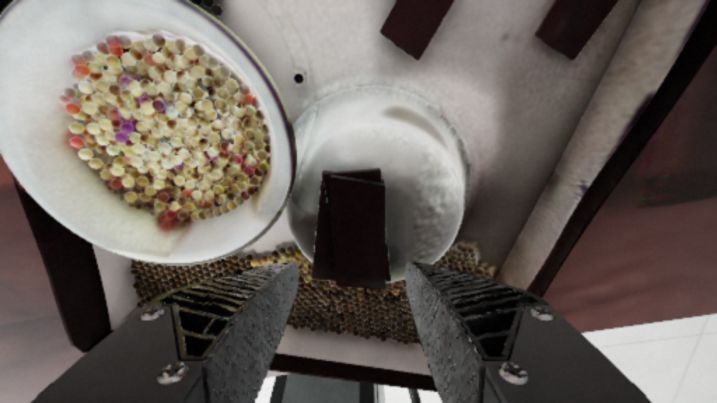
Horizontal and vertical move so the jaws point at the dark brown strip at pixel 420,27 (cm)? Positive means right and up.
(3.0, 10.3)
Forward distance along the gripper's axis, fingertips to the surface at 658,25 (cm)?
1.3
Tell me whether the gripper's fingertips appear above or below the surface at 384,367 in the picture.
above
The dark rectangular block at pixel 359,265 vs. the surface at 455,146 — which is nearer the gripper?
dark rectangular block at pixel 359,265
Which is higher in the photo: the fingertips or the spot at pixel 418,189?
the spot at pixel 418,189
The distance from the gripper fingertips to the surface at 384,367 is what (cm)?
11.5
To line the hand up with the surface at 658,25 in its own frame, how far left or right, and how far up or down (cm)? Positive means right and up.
(12.3, 9.9)
